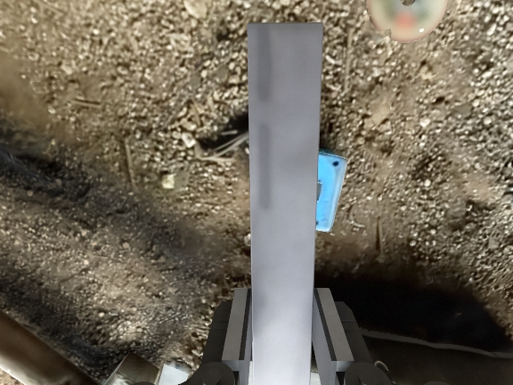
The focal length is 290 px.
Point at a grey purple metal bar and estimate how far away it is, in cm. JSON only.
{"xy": [277, 325], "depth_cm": 11.8}
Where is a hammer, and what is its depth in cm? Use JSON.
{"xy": [0, 349], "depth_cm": 25.6}
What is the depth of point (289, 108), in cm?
9.9
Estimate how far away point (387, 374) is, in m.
0.228
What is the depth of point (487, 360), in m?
0.272
